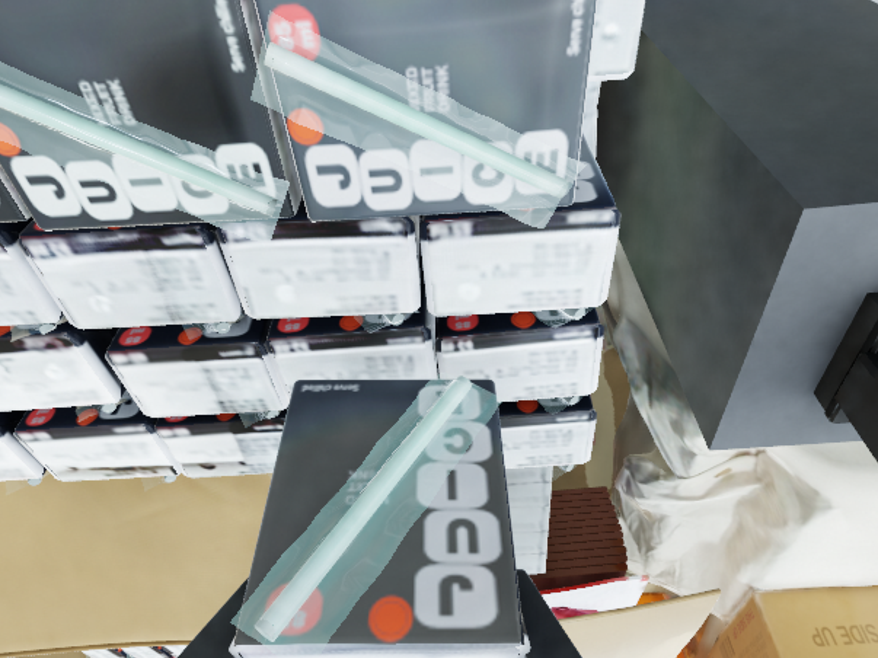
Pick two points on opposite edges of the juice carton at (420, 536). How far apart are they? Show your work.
Real size ≈ 4.7 cm
Edge pixels: (257, 538), (512, 536)
Size in the image = √((512 − 257)² + (538 − 536)²) = 255 px
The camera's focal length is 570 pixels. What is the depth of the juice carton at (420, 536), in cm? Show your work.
Depth = focal length × real size / size in the image = 570 × 4.7 / 255 = 10.5 cm
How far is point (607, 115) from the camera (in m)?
0.449
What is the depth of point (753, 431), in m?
0.289
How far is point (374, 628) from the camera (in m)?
0.093
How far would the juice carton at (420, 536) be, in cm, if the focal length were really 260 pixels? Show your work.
Depth = focal length × real size / size in the image = 260 × 4.7 / 255 = 4.8 cm
